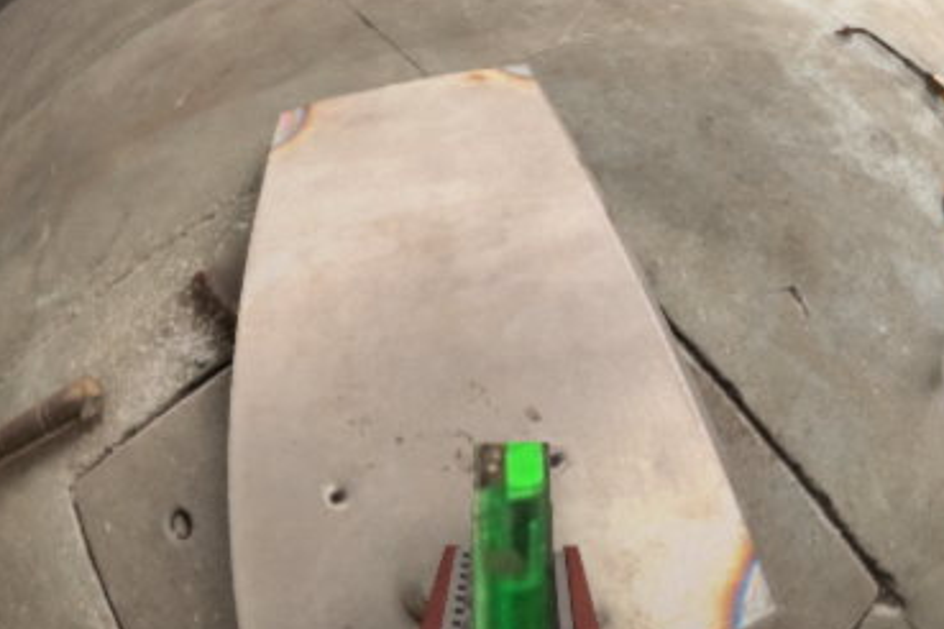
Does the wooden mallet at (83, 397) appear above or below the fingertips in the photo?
Above
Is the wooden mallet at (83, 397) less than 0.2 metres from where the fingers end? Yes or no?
No
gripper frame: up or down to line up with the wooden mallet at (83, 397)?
Down
